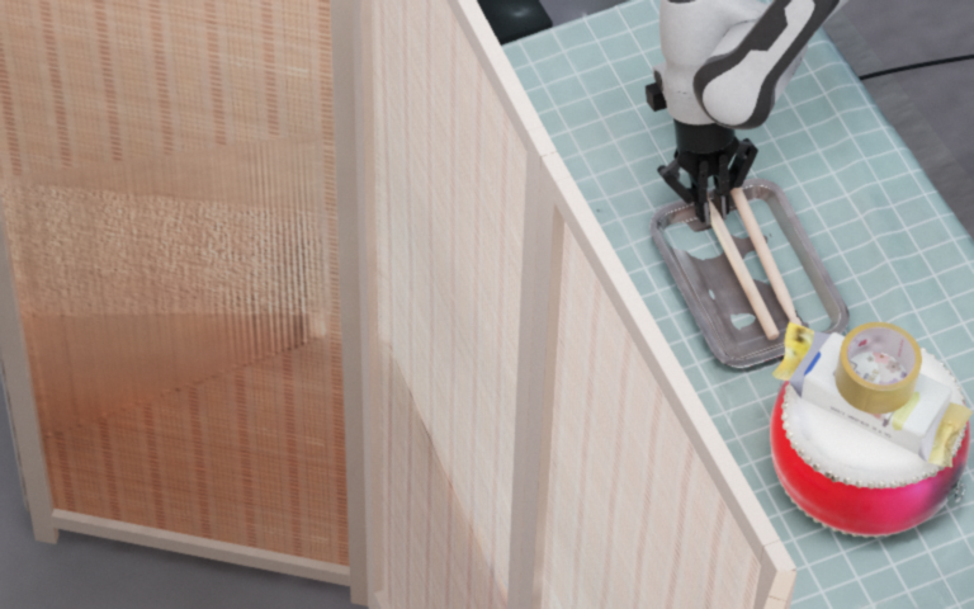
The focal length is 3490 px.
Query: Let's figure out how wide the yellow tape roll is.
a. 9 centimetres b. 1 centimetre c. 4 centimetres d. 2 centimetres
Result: a
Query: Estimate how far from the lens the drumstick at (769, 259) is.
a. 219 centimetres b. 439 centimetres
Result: b
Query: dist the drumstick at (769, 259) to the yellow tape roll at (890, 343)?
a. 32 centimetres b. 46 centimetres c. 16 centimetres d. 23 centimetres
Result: a
